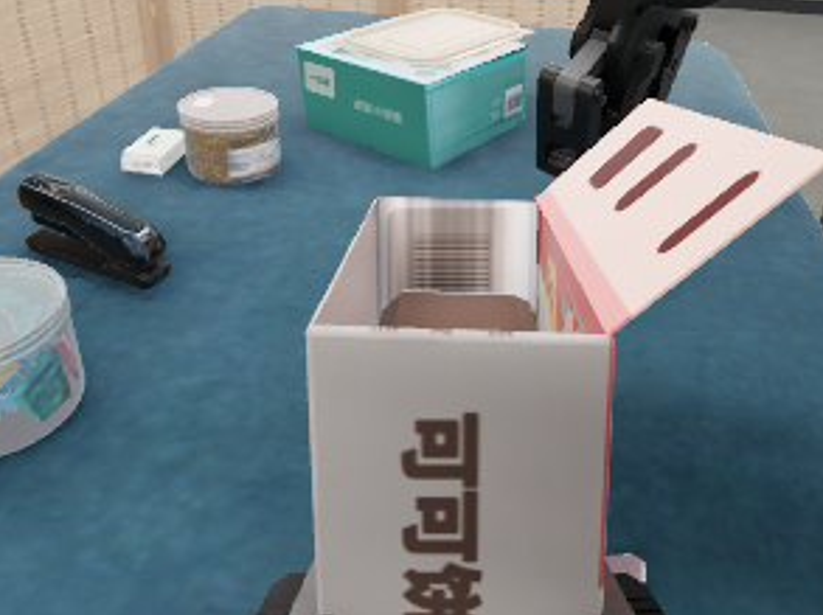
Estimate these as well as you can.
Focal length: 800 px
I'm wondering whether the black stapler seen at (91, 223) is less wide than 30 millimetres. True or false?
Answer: false
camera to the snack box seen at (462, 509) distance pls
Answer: roughly 116 millimetres
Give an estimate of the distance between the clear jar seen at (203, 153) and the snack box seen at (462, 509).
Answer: roughly 622 millimetres
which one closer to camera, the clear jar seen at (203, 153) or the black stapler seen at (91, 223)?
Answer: the black stapler
